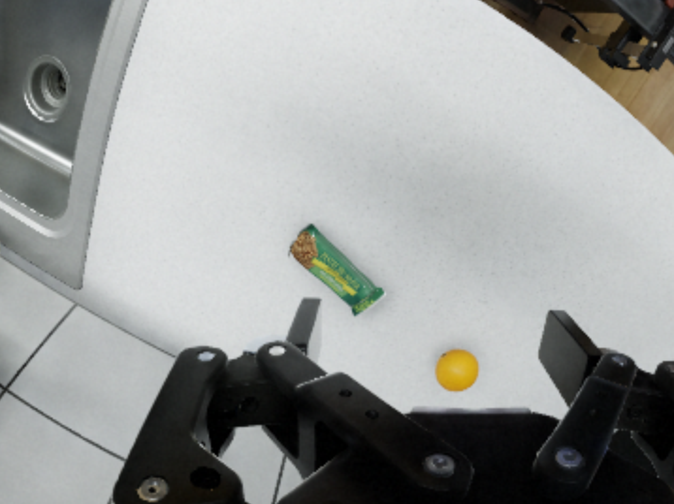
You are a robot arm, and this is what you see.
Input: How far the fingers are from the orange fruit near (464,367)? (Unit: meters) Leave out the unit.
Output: 0.399
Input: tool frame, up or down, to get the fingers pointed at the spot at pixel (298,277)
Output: down
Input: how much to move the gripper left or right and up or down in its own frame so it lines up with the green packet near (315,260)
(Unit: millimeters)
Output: left 87; down 83
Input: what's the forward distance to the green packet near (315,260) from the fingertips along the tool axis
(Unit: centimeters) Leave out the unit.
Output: 31.3
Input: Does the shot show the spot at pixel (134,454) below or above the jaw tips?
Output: below
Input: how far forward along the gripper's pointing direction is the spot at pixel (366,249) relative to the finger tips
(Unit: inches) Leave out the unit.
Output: 13.1
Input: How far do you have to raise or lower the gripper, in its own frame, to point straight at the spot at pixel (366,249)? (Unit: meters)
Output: down 0.075
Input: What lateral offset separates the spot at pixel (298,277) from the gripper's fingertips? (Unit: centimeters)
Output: left 11.3
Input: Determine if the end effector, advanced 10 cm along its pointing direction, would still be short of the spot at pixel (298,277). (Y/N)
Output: Y
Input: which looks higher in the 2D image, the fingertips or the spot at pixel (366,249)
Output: the spot at pixel (366,249)
